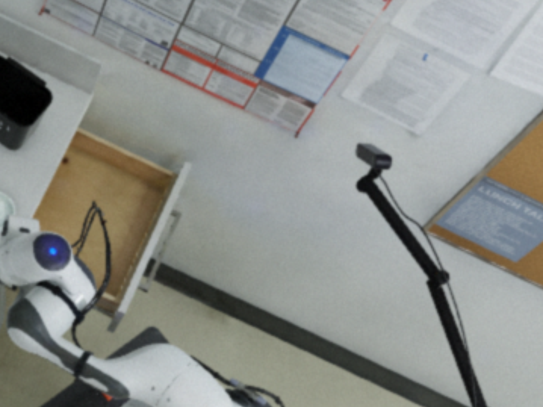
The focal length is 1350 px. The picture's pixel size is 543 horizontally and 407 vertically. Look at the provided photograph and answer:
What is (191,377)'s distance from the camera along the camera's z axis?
7.638 ft

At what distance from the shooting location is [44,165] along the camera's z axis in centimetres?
324.7

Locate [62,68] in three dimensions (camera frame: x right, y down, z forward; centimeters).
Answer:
(-51.5, -33.2, 330.5)

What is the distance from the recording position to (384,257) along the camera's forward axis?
11.698 ft

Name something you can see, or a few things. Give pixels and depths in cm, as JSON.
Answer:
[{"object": "black landfill bin", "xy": [2, 90], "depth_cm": 325.1}]

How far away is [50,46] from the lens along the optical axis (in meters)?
3.237

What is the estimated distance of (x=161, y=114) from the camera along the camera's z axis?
3.344m

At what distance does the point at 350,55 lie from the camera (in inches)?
113.52

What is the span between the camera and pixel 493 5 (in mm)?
2611

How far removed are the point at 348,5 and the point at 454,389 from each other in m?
1.691

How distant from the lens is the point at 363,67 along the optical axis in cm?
290.5

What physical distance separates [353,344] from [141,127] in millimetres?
1053

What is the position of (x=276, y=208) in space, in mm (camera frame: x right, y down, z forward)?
(10, 12, 3541)
